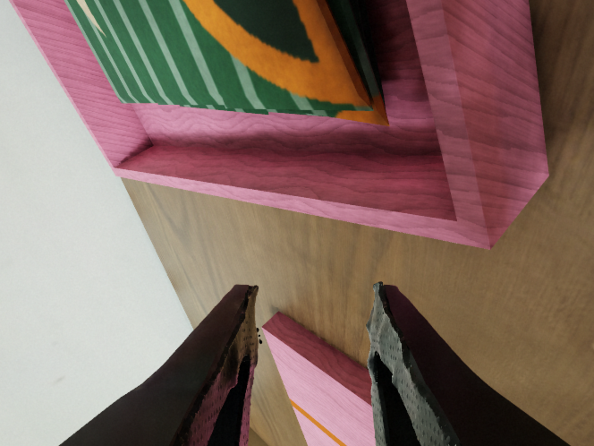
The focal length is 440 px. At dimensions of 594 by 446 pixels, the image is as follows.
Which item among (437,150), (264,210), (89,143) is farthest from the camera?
(89,143)

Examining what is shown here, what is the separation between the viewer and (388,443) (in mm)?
81

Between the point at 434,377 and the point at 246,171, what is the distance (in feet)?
0.547

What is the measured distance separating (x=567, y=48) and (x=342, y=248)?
15.3cm

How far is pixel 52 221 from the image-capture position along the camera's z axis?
17.67 inches

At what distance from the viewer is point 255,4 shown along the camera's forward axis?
0.455 ft

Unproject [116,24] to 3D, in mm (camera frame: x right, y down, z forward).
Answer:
(-90, -99, 220)

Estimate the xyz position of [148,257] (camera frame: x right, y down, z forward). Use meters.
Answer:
(-0.186, 0.043, 0.558)

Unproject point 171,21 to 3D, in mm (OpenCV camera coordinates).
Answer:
(-51, -81, 178)

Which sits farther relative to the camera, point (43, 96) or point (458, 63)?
point (43, 96)

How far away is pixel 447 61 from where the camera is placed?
0.309 feet

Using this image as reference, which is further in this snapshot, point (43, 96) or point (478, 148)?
point (43, 96)

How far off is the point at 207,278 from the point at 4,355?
227 millimetres

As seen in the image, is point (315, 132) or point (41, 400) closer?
point (315, 132)

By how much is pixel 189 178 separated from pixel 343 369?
0.175m

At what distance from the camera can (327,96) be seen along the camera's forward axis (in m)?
0.140

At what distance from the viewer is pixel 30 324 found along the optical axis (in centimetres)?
48.0

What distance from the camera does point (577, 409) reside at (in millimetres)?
188

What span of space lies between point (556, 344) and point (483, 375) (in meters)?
0.055

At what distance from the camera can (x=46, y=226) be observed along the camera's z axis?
44.6cm

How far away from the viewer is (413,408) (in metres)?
0.062

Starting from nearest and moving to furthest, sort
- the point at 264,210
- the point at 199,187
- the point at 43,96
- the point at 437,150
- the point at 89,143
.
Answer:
the point at 437,150
the point at 199,187
the point at 264,210
the point at 43,96
the point at 89,143

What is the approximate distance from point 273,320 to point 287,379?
66 mm
